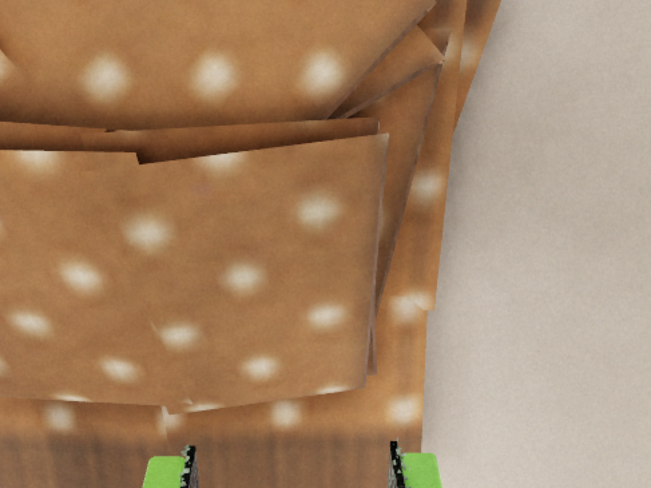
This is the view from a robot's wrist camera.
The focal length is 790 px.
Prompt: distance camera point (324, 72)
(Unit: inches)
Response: That's 7.3 inches.

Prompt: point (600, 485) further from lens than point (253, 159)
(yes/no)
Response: yes

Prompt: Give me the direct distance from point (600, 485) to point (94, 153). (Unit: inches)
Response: Looks like 8.1 inches.

